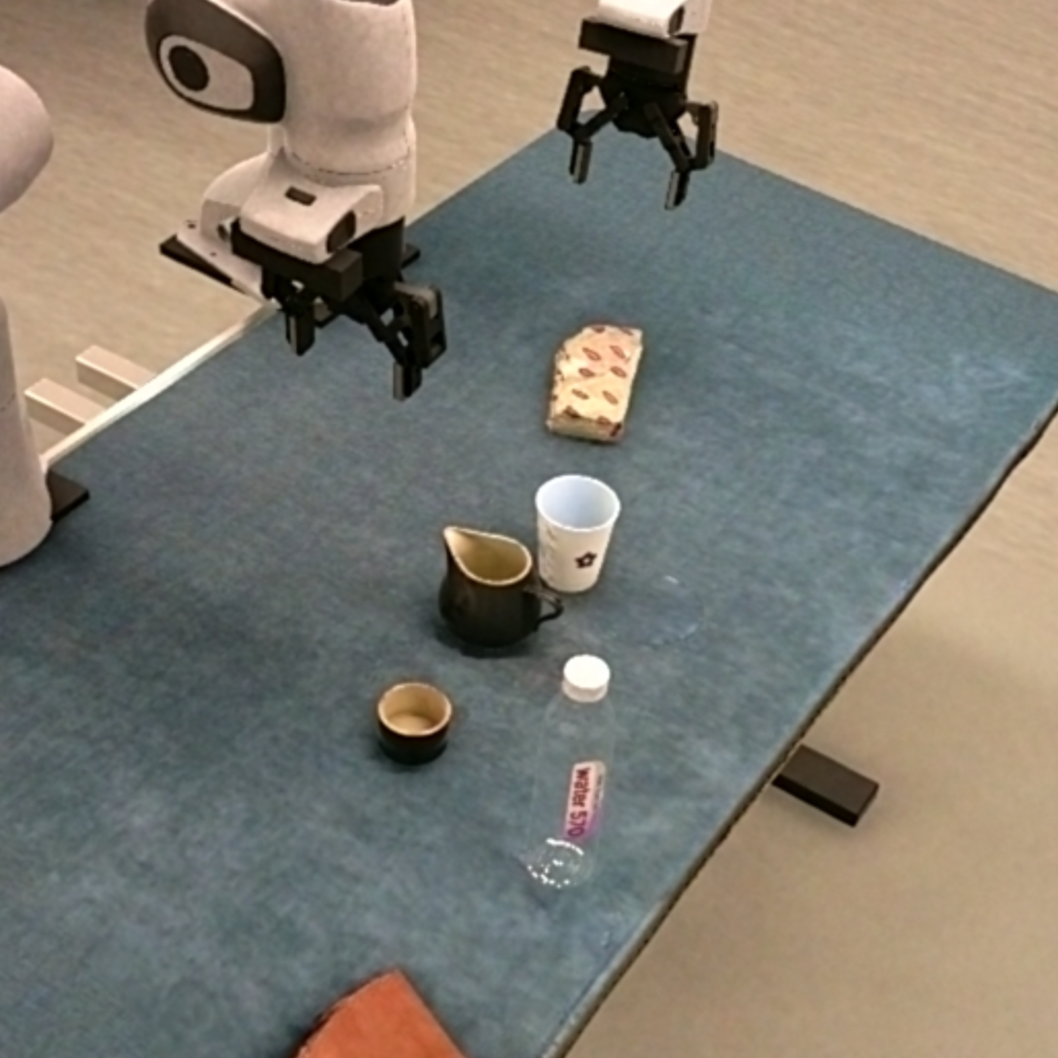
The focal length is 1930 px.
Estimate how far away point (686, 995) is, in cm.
232.0
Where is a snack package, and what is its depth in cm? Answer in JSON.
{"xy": [585, 381], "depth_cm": 189.0}
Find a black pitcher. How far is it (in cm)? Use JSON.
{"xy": [478, 585], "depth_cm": 160.0}
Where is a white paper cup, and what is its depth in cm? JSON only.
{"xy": [562, 505], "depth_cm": 171.4}
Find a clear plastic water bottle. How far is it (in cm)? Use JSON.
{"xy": [565, 744], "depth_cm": 135.8}
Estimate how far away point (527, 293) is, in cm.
202.6
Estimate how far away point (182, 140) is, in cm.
347.5
